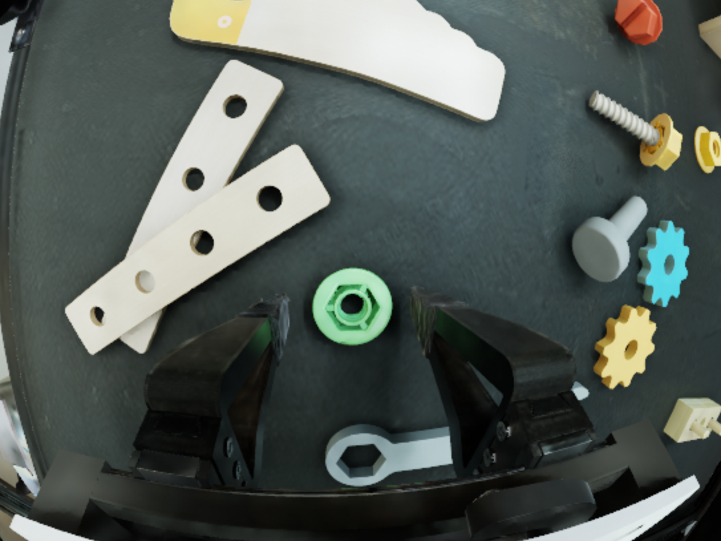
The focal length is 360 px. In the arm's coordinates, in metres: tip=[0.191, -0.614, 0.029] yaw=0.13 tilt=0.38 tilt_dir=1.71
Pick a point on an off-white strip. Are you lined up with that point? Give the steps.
Off-white strip: pixel (226, 206)
Going straight down, the gripper lands at: (349, 293)
Error right in the image ≈ -0.051 m
Error up in the image ≈ 0.040 m
Image right, in the arm's axes = (cos(yaw), sin(yaw)) = (cos(0.13), sin(0.13)) = (0.992, 0.130)
Image up, in the arm's axes = (-sin(yaw), cos(yaw)) = (-0.130, 0.992)
Move = error right × image right + error up × image up = -0.051 × (0.992, 0.130) + 0.040 × (-0.130, 0.992) = (-0.056, 0.033) m
New position = tip + move = (0.191, -0.614) + (-0.056, 0.033) = (0.135, -0.581) m
Length of the move = √((-0.056)² + 0.033²) = 0.065 m
Lined up (within 0.02 m)? 0.065 ≥ 0.02, so no
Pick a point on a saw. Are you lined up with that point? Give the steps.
Saw: pixel (391, 49)
Going straight down, the gripper lands at: (349, 293)
Error right in the image ≈ 0.023 m
Error up in the image ≈ 0.110 m
Image right, in the arm's axes = (cos(yaw), sin(yaw)) = (cos(0.13), sin(0.13)) = (0.992, 0.130)
Image up, in the arm's axes = (-sin(yaw), cos(yaw)) = (-0.130, 0.992)
Move = error right × image right + error up × image up = 0.023 × (0.992, 0.130) + 0.110 × (-0.130, 0.992) = (0.009, 0.112) m
New position = tip + move = (0.191, -0.614) + (0.009, 0.112) = (0.200, -0.502) m
Length of the move = √(0.009² + 0.112²) = 0.112 m
Lined up (within 0.02 m)? 0.112 ≥ 0.02, so no
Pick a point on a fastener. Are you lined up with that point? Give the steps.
Fastener: pixel (657, 136)
Going straight down, the gripper lands at: (349, 293)
Error right in the image ≈ 0.177 m
Error up in the image ≈ 0.082 m
Image right, in the arm's axes = (cos(yaw), sin(yaw)) = (cos(0.13), sin(0.13)) = (0.992, 0.130)
Image up, in the arm's axes = (-sin(yaw), cos(yaw)) = (-0.130, 0.992)
Move = error right × image right + error up × image up = 0.177 × (0.992, 0.130) + 0.082 × (-0.130, 0.992) = (0.165, 0.104) m
New position = tip + move = (0.191, -0.614) + (0.165, 0.104) = (0.356, -0.510) m
Length of the move = √(0.165² + 0.104²) = 0.195 m
Lined up (within 0.02 m)? 0.195 ≥ 0.02, so no
